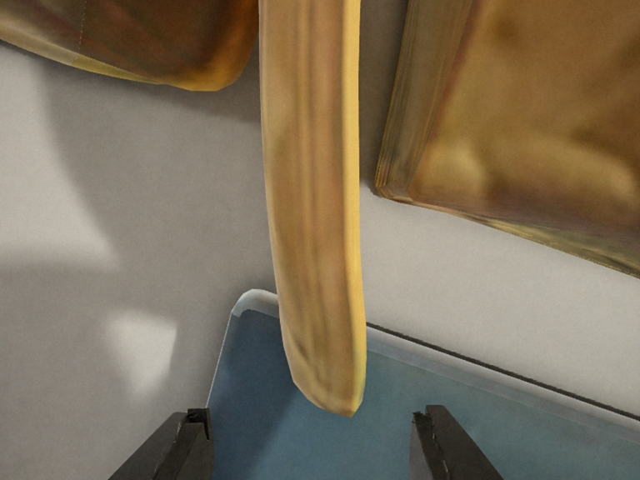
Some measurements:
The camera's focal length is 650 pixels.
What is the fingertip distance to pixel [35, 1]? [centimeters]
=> 7.6 cm
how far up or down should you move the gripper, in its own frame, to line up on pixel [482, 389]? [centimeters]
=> down by 1.6 cm
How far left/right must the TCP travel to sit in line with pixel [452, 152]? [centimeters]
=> right by 1.8 cm
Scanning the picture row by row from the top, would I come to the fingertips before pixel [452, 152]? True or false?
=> false
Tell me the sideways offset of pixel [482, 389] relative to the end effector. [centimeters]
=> right by 3.2 cm
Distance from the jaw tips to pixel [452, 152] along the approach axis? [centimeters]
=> 0.9 cm
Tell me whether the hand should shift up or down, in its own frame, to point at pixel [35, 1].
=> up
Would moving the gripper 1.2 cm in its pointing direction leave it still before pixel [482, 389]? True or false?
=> true
